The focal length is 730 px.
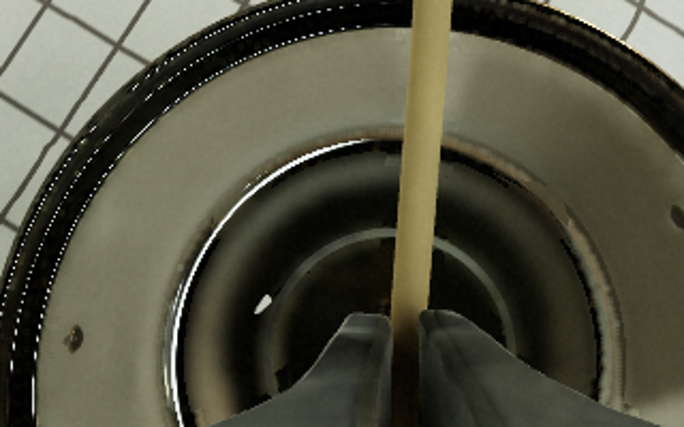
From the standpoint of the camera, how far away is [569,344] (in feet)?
1.036

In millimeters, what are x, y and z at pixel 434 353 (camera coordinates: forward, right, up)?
(90, 12, -18)

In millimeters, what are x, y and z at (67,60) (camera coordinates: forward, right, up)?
(342, -126, 70)

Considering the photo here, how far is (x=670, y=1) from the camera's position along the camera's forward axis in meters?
0.335

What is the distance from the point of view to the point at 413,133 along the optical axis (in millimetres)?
115

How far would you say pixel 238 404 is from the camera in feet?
1.043

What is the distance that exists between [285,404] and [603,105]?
0.178 meters

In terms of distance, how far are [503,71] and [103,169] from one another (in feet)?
0.415

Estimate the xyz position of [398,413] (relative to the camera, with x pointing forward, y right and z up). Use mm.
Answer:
(108, 9, -30)

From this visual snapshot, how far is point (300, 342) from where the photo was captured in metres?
0.320

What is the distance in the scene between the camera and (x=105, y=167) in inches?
8.29

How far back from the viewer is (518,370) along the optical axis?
7.8 cm

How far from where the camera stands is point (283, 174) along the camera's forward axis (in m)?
0.329

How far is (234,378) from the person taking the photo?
0.319 meters
